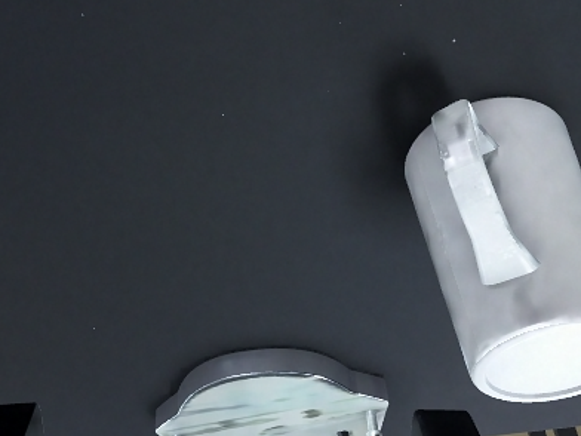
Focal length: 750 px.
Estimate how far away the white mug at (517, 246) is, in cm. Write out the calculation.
True size ≈ 14.0 cm
Edge pixels: (470, 104), (568, 397)
Size in pixels = √((568 - 470)² + (397 - 104)²) = 309 px
Depth = focal length × true size / size in pixels = 750 × 14.0 / 309 = 34.0 cm
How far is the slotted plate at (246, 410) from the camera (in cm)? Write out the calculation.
True size ≈ 17.9 cm
Edge pixels: (155, 430), (380, 430)
Size in pixels = 380 - 155 = 225 px
Depth = focal length × true size / size in pixels = 750 × 17.9 / 225 = 59.7 cm
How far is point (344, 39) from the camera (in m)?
0.338
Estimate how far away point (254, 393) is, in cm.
55.8
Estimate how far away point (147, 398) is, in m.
0.607
